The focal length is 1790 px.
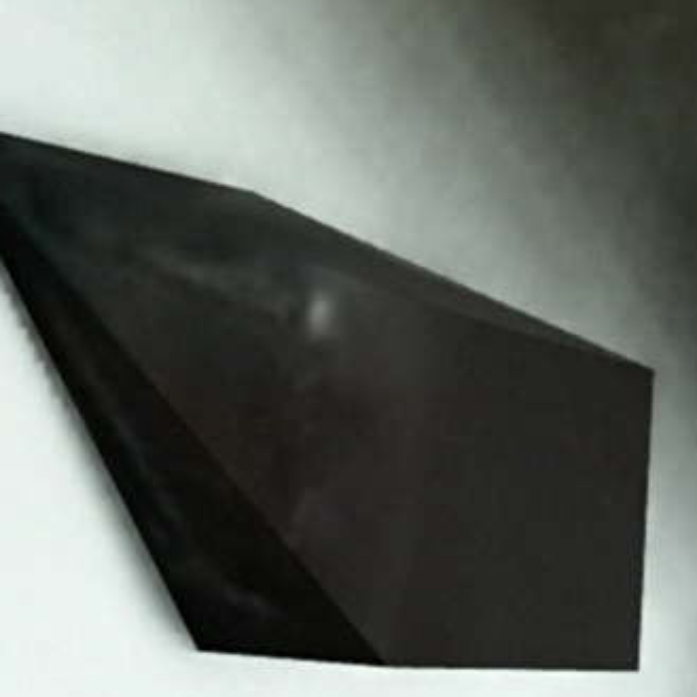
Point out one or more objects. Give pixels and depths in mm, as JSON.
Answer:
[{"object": "dark wedge-shaped container", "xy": [462, 498], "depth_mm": 309}]

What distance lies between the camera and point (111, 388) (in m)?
0.292

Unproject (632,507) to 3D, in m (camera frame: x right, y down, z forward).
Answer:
(0.056, 0.032, 0.351)

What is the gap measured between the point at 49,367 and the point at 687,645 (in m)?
0.219

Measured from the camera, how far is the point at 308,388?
293mm

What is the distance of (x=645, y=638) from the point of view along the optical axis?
438 mm

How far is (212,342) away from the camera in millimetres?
289

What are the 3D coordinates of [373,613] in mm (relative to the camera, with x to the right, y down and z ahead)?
(4, 43, 292)

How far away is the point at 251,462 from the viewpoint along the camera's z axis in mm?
289

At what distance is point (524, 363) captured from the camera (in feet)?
1.064

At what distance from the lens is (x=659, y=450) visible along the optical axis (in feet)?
1.465

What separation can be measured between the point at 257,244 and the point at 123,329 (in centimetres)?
2.6

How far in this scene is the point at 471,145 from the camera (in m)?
0.390

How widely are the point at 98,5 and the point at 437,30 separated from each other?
95 millimetres

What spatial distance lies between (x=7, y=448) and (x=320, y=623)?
58mm
